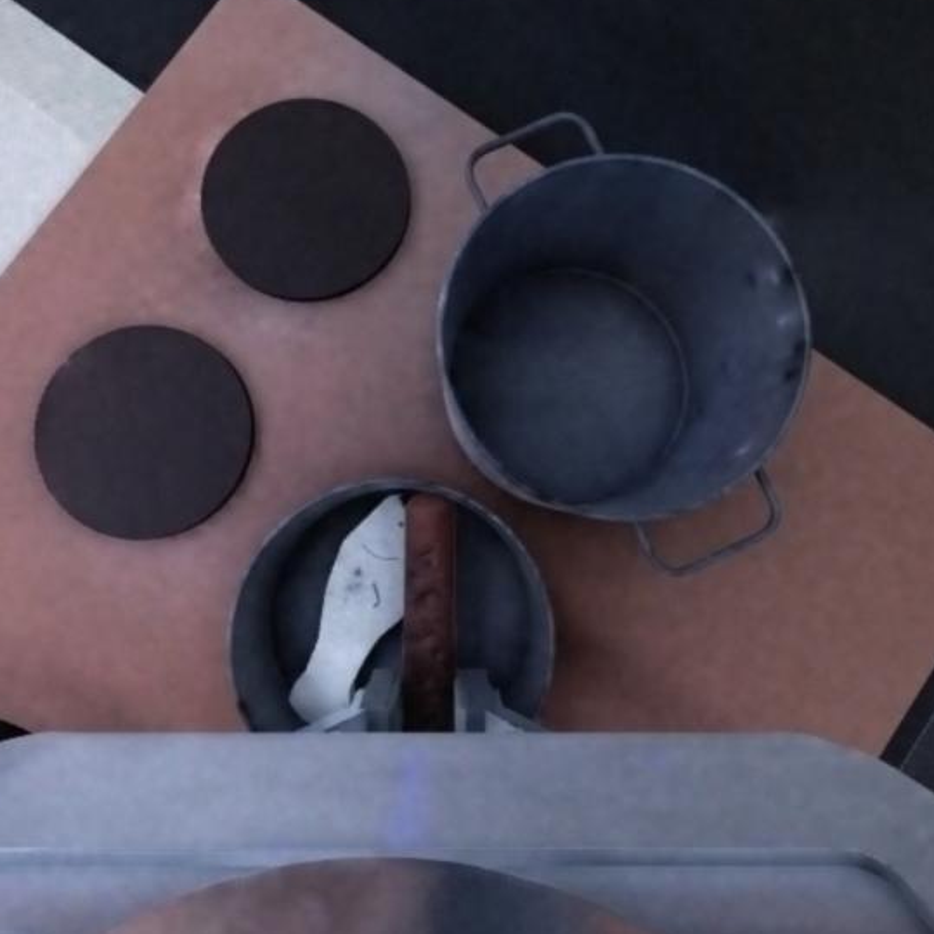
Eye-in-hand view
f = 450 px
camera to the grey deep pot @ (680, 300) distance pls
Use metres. 0.193m
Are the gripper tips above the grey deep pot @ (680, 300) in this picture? no
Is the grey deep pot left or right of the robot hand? right
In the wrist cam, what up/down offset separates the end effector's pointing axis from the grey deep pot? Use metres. 0.158m up
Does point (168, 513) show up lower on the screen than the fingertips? no
